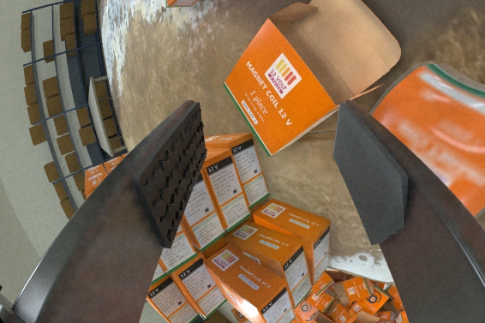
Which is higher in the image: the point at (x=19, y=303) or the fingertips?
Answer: The fingertips are higher in the image.
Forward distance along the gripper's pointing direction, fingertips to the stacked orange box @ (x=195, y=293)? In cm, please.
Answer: Approximately 3.7 centimeters.
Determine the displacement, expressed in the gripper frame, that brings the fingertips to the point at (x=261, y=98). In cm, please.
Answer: The TCP reaches the point at (x=261, y=98) after a tool-frame translation of 0.7 centimeters to the left, 3.0 centimeters down and 14.2 centimeters forward.
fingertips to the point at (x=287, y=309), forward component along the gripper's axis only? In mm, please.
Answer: Still 21 millimeters.
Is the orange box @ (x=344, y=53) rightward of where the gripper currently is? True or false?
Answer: true
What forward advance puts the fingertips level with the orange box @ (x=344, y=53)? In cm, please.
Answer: About 13.2 centimeters, forward only.
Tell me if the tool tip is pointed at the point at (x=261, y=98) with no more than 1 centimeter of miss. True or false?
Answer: false
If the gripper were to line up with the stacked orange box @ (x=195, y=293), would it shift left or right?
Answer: Left, judging by the image.
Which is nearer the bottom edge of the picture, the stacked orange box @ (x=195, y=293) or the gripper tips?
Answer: The stacked orange box @ (x=195, y=293) is closer to the bottom edge than the gripper tips.
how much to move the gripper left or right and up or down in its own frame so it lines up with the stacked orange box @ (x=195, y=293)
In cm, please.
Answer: Move the gripper 10.1 centimeters to the left and 25.2 centimeters down.
